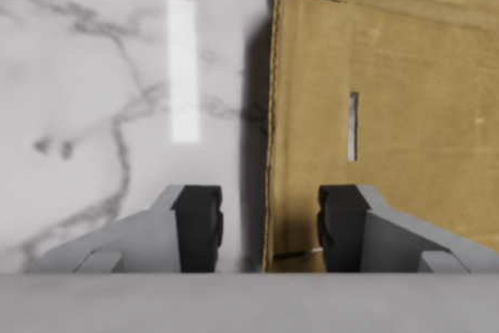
Required end-effector translation to the point at (485, 225)?
A: right by 10.5 centimetres, then up by 3.6 centimetres, then forward by 4.7 centimetres B: left by 10.5 centimetres, then down by 3.6 centimetres, then forward by 4.7 centimetres C: right by 10.5 centimetres, then down by 3.6 centimetres, then forward by 4.7 centimetres D: left by 10.5 centimetres, then up by 3.6 centimetres, then forward by 4.7 centimetres
C: right by 10.5 centimetres, then down by 3.6 centimetres, then forward by 4.7 centimetres
Required end-effector translation to the point at (384, 24)?
A: left by 4.9 centimetres, then up by 5.5 centimetres, then forward by 5.8 centimetres B: right by 4.9 centimetres, then down by 5.5 centimetres, then forward by 5.8 centimetres C: right by 4.9 centimetres, then up by 5.5 centimetres, then forward by 5.8 centimetres D: left by 4.9 centimetres, then down by 5.5 centimetres, then forward by 5.8 centimetres
C: right by 4.9 centimetres, then up by 5.5 centimetres, then forward by 5.8 centimetres
Required end-effector translation to the point at (441, 62)?
A: left by 8.0 centimetres, then down by 3.9 centimetres, then forward by 6.5 centimetres B: right by 8.0 centimetres, then up by 3.9 centimetres, then forward by 6.5 centimetres C: left by 8.0 centimetres, then up by 3.9 centimetres, then forward by 6.5 centimetres D: right by 8.0 centimetres, then down by 3.9 centimetres, then forward by 6.5 centimetres
B: right by 8.0 centimetres, then up by 3.9 centimetres, then forward by 6.5 centimetres
